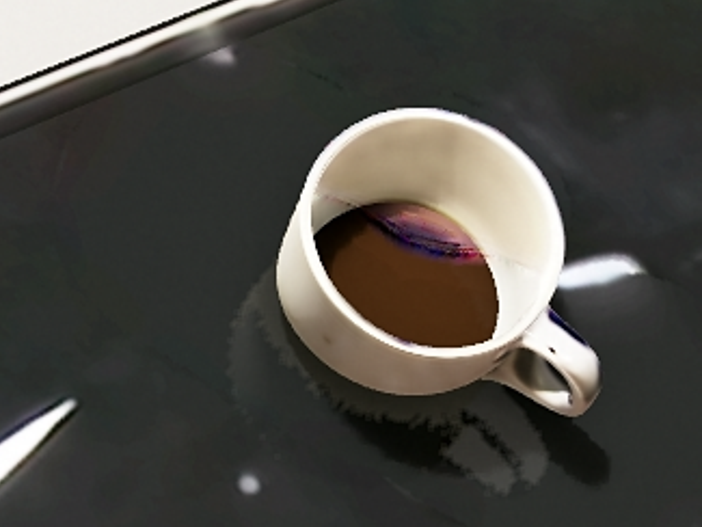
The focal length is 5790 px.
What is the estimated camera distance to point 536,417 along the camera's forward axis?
1.94 meters

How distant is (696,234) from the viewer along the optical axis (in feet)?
6.50

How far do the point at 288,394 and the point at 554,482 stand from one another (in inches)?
3.70

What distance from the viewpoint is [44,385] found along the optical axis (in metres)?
1.91

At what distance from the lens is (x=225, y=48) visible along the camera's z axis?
1.97 metres

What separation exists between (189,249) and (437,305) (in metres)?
0.09

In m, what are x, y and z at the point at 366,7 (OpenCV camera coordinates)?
(0.005, -0.088, 1.987)

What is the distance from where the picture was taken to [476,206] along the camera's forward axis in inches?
76.41

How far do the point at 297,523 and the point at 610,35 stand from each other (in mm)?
216

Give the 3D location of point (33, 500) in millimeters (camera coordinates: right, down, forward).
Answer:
(-104, 77, 1896)

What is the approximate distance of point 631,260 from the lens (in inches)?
77.65

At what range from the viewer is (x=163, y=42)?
77.44 inches

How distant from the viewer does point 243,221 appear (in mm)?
1948

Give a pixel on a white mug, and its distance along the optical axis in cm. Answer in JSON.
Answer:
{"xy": [422, 303], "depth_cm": 193.8}

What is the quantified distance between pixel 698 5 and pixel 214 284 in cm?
20.7
